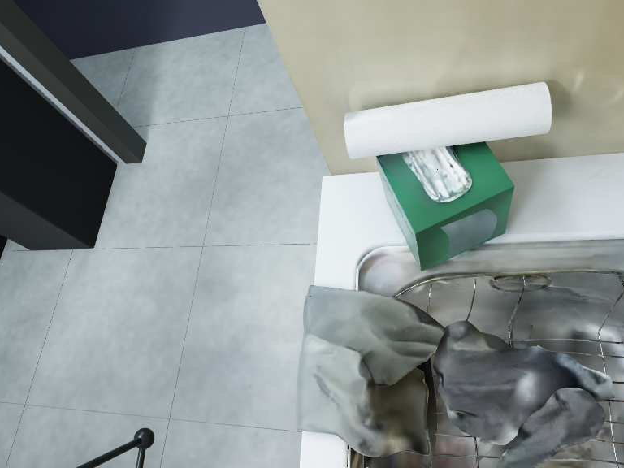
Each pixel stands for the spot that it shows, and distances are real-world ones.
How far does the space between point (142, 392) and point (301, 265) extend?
2.240 ft

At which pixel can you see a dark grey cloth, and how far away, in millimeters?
[511, 407], 669 millimeters

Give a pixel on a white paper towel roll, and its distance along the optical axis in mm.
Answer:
(468,114), 541 mm

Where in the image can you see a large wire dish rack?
(569,270)

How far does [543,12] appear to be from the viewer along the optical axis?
47.5 centimetres

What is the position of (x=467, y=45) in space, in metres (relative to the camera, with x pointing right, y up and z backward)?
(0.159, 0.194, -0.516)

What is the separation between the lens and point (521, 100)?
0.531 meters

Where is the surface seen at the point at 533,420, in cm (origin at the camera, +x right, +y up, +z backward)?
(26.6, -22.5, -61.1)

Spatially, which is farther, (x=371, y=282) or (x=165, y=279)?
(x=165, y=279)

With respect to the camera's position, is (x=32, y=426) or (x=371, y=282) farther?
(x=32, y=426)

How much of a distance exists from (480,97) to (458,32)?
7.8cm

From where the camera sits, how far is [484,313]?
783 millimetres

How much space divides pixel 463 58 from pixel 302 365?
40.9cm

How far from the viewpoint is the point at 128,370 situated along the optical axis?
65.62 inches

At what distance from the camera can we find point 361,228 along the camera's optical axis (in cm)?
70.8

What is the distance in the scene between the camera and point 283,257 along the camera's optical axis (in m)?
1.696

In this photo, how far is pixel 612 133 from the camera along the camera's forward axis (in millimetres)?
630

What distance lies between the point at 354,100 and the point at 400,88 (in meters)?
0.057

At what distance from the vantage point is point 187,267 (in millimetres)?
1782

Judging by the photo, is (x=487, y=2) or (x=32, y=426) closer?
(x=487, y=2)
